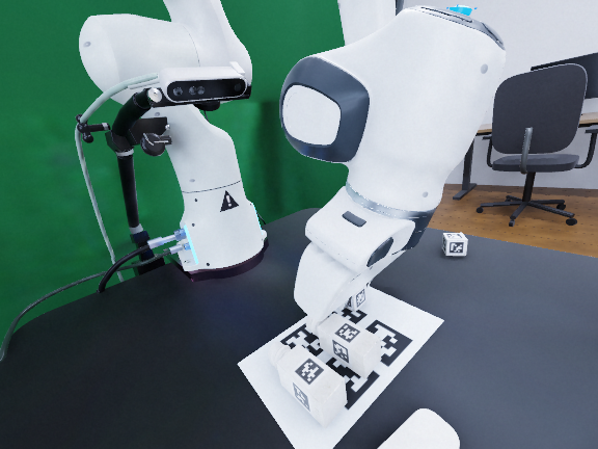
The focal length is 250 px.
the white block at x=329, y=386 depth value = 20.9 centimeters.
the point at x=374, y=196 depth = 21.4 centimeters.
the point at x=479, y=247 depth (from camera) = 43.8 centimeters.
